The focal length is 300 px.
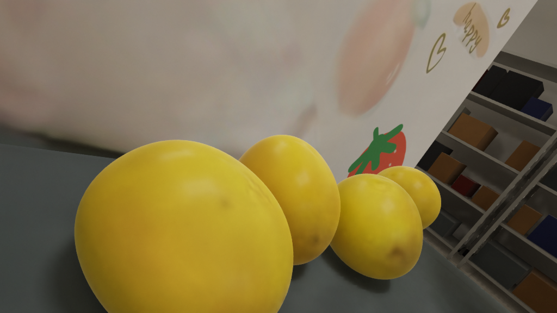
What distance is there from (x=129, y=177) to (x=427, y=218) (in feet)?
0.971

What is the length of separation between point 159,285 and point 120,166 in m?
0.044

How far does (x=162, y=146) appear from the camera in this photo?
0.384ft

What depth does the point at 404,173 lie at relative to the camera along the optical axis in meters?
0.319

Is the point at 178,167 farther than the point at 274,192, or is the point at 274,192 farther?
the point at 274,192

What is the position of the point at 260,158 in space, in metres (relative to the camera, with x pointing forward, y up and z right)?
(0.185, -0.001, -0.011)

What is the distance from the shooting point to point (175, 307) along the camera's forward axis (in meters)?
0.097

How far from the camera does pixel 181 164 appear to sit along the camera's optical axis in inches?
4.32

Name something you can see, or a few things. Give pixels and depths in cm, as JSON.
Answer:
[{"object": "yellow fruit", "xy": [210, 212], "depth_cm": 10.5}]

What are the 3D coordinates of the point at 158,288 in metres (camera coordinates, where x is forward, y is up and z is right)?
(0.097, -0.042, -0.038)

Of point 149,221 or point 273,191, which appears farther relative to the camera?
point 273,191

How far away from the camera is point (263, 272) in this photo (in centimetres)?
10.9

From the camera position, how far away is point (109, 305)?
0.102m

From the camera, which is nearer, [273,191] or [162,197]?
[162,197]

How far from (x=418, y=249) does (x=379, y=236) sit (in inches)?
1.41

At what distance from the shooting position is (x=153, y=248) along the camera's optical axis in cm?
9.7

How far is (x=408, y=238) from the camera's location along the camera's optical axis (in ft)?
0.717

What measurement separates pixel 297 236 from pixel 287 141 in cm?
5.9
